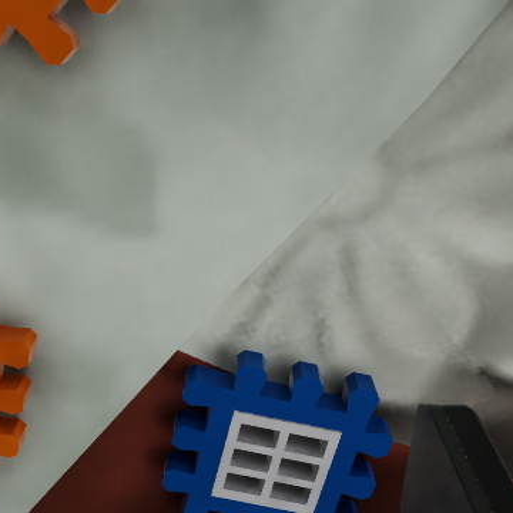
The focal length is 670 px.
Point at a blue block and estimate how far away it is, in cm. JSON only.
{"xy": [304, 452], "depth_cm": 15.1}
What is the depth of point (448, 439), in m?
0.073
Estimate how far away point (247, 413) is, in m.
0.147
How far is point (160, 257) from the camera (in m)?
0.140
